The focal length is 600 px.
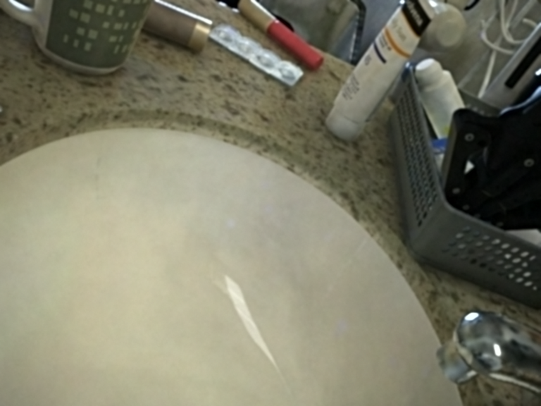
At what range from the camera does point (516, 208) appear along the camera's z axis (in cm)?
46.1

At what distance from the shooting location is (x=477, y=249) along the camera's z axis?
447mm

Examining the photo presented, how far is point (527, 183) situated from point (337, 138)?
0.604 ft

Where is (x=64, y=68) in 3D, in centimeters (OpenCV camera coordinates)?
(-15.4, -10.0, 44.6)

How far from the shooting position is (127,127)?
457 millimetres

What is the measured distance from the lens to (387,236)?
1.589ft

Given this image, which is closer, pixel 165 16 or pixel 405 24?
pixel 405 24

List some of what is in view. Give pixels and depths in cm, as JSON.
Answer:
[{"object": "grey tray", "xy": [524, 279], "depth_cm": 46.4}, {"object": "beige cosmetic tube", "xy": [189, 33], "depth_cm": 53.5}, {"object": "lip gloss tube", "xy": [293, 44], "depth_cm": 63.2}, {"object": "white cord", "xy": [501, 17], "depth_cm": 73.8}]

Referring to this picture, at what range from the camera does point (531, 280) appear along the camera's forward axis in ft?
1.520

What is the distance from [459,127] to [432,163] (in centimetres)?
6.9

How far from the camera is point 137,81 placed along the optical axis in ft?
1.561

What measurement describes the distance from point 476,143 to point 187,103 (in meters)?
0.225

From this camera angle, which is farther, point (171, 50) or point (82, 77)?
point (171, 50)

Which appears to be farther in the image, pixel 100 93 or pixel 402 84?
pixel 402 84

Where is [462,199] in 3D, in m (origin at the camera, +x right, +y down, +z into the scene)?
(0.140, -0.002, 0.438)

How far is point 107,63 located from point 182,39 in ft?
0.357

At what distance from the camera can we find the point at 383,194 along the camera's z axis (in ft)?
1.693

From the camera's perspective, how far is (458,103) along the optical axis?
58.4 cm
